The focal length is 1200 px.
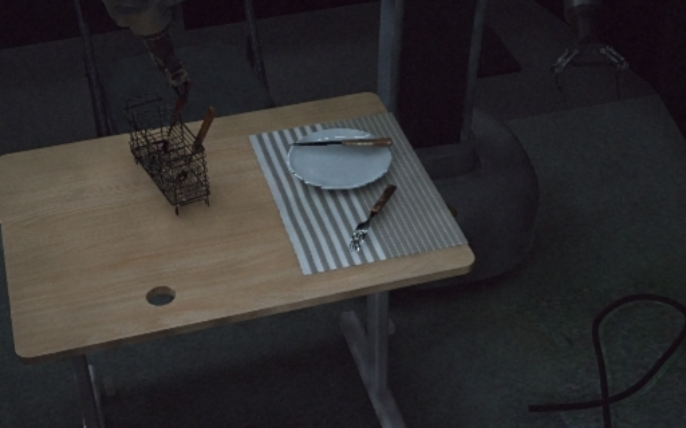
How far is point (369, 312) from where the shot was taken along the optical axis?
2533mm

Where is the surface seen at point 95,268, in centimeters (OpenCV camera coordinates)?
(-43.5, 9.5, 210.3)

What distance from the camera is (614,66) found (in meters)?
2.330

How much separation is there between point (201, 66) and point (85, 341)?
1.164 m

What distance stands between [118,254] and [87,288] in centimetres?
9.8

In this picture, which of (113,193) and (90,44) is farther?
(90,44)

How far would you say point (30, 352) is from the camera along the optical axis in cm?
193.9

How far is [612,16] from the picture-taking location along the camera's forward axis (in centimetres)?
342.1

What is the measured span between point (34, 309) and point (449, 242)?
73.1 centimetres

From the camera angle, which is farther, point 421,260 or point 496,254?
point 496,254

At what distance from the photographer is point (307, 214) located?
220.9 centimetres

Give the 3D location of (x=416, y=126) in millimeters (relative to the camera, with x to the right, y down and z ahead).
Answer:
(170, -204, 2780)

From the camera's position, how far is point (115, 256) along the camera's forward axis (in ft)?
6.982

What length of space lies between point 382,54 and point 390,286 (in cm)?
81.4

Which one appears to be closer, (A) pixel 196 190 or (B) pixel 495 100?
(A) pixel 196 190

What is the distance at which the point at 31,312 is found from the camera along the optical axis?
201.5cm

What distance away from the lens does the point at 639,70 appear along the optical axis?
3.376 m

